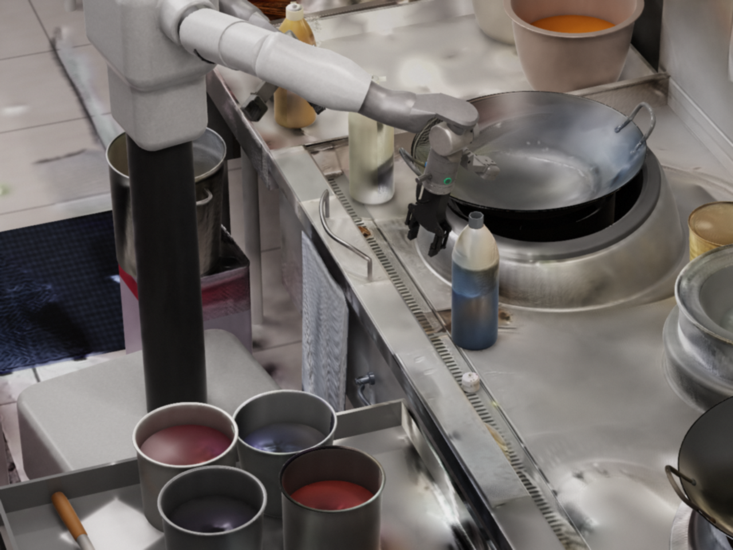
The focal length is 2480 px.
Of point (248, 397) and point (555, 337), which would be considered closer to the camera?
point (555, 337)

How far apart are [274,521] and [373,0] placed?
184.4cm

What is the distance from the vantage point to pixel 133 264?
5462mm

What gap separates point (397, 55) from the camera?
556.6 centimetres

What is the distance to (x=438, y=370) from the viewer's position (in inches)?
176.17

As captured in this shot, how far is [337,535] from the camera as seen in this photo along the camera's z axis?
4.026 meters

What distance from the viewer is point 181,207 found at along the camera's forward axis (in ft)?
16.118

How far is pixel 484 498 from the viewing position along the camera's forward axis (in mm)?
4173

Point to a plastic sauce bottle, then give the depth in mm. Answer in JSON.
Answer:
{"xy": [473, 321], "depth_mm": 4590}

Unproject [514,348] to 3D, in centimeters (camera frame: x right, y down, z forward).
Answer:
(27.6, 13.6, 464.0)

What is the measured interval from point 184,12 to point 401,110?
509 mm

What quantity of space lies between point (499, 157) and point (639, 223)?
36.3cm

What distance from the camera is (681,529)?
4078mm

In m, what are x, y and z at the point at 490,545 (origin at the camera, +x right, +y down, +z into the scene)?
(0.204, 0.444, 4.083)

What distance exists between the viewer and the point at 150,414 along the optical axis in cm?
421.1

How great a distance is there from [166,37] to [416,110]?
59.0cm

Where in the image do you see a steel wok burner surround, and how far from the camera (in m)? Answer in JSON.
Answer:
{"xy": [570, 287], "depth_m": 4.726}

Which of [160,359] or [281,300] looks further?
[281,300]
